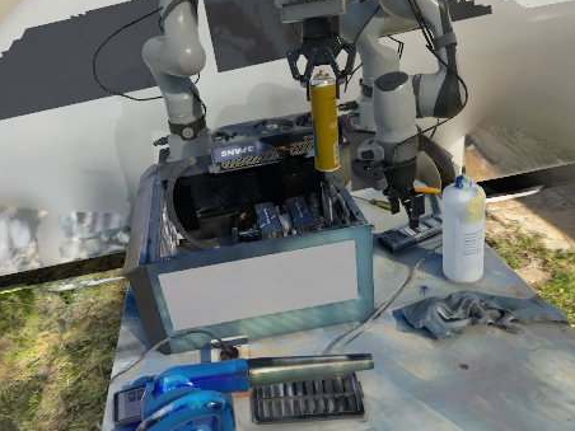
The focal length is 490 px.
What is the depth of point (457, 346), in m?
0.913
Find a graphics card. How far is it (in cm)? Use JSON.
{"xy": [297, 132], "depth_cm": 119.2}
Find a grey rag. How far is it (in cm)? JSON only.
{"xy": [449, 308], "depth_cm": 96.4}
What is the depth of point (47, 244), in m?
2.212
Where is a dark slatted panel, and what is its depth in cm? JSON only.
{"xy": [313, 416], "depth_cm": 83.6}
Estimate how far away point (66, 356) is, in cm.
214.8
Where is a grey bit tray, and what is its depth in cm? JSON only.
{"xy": [397, 233], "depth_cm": 122.4}
